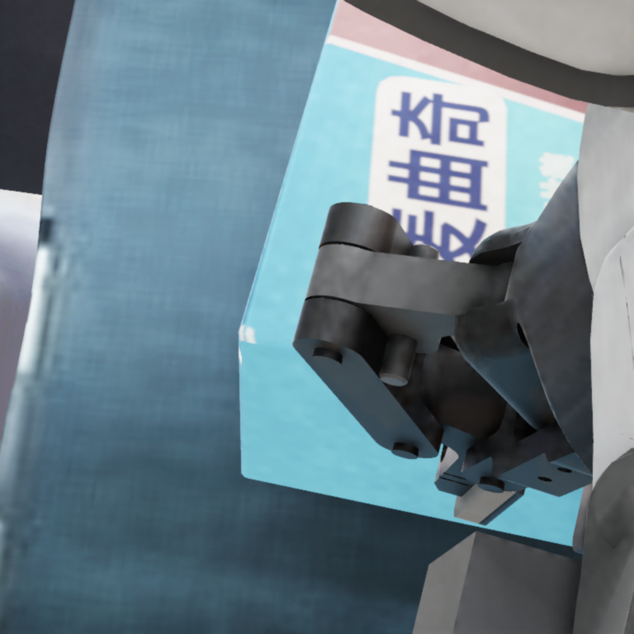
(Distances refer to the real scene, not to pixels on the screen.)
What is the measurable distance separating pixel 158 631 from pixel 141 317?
96mm

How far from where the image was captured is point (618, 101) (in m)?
0.136

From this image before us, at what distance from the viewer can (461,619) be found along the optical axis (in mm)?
208

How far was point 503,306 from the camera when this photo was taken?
27.8 centimetres

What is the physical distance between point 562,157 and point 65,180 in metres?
0.176

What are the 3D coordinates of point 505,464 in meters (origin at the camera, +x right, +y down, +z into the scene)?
(0.033, 0.025, 0.323)

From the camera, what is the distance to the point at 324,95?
17.09 inches

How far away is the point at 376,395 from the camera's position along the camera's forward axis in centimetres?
31.6

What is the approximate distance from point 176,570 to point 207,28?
0.625 feet

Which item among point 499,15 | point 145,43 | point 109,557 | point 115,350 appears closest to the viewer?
point 499,15

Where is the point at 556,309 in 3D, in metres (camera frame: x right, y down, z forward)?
(0.032, -0.001, 0.253)

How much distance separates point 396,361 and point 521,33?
0.171 meters

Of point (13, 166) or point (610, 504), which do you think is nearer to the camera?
point (610, 504)

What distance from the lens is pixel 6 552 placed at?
0.471m

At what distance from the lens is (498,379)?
11.58 inches

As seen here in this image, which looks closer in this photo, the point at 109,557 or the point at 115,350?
the point at 109,557

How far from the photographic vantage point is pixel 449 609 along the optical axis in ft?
0.699

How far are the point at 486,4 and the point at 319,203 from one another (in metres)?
0.278

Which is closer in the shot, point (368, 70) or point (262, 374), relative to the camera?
point (262, 374)

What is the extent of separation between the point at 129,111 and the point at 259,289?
177 mm

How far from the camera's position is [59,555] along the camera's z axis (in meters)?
0.471

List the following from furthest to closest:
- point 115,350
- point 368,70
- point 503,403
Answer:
point 115,350, point 368,70, point 503,403

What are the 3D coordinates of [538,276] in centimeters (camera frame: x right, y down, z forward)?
(3.1, -0.6, 26.3)
